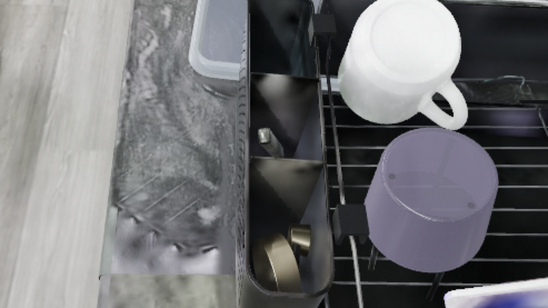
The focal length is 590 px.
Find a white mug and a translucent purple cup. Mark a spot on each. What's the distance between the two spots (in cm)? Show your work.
White mug: pixel (395, 31), depth ≈ 41.1 cm
Translucent purple cup: pixel (436, 207), depth ≈ 33.4 cm
Offset across the image ≈ 11.6 cm
Depth offset = 41.1 - 33.4 = 7.7 cm
Straight-line distance = √(offset across the image² + depth offset²) = √(11.6² + 7.7²) = 13.9 cm
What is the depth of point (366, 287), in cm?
50.0
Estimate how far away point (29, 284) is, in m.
1.39
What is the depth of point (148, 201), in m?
0.54
